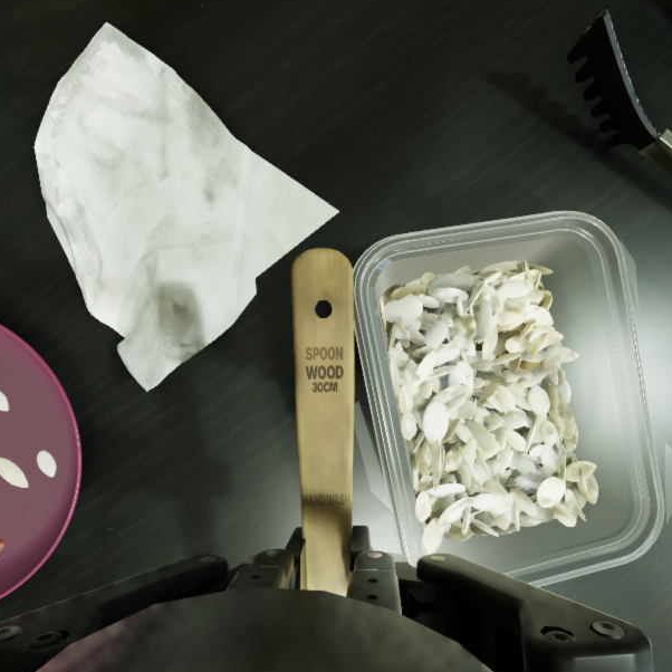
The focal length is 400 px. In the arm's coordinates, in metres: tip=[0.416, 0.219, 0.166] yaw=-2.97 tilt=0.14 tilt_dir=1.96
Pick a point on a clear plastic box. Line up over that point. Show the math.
Clear plastic box: pixel (589, 408)
Going straight down, the gripper lands at: (334, 480)
Offset right in the image: about 0.143 m
Offset up in the image: about 0.052 m
Image right, in the arm's axes = (cos(yaw), sin(yaw)) = (cos(-2.97), sin(-2.97)) = (-0.985, -0.171)
Image up, in the arm's axes = (-sin(yaw), cos(yaw)) = (0.171, -0.985)
Move = offset right * image right + offset up * image up = 0.143 * (-0.985, -0.171) + 0.052 * (0.171, -0.985) = (-0.132, -0.076) m
Target = tip + move = (0.416, 0.219) + (-0.132, -0.076) = (0.284, 0.143) m
Distance to move = sqrt((-0.132)^2 + (-0.076)^2) = 0.152 m
Lined up before moving (within 0.02 m)? 0.152 >= 0.02, so no
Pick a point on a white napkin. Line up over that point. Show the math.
White napkin: pixel (146, 155)
Going straight down, the gripper lands at: (334, 480)
Offset right in the image: about -0.114 m
Offset up in the image: about 0.202 m
Image right, in the arm's axes = (cos(yaw), sin(yaw)) = (cos(-2.97), sin(-2.97)) = (-0.985, -0.171)
Image up, in the arm's axes = (-sin(yaw), cos(yaw)) = (0.171, -0.985)
Move = offset right * image right + offset up * image up = -0.114 * (-0.985, -0.171) + 0.202 * (0.171, -0.985) = (0.147, -0.179) m
Target = tip + move = (0.416, 0.219) + (0.147, -0.179) = (0.563, 0.040) m
Distance to move = sqrt(0.147^2 + (-0.179)^2) = 0.232 m
Lined up before moving (within 0.02 m)? 0.232 >= 0.02, so no
